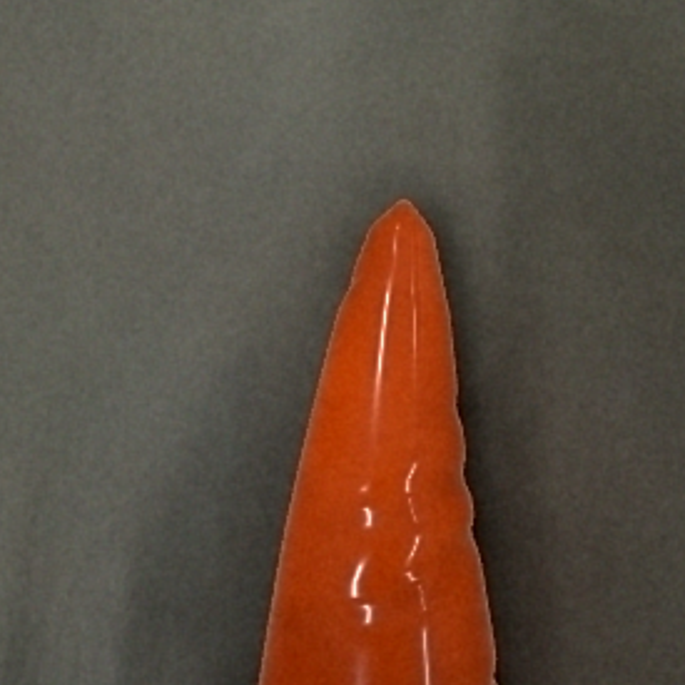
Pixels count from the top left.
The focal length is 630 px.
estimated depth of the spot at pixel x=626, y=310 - 11.5cm
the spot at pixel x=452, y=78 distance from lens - 12.6cm
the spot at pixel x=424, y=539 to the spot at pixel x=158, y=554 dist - 5.8cm
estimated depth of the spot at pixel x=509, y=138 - 12.3cm
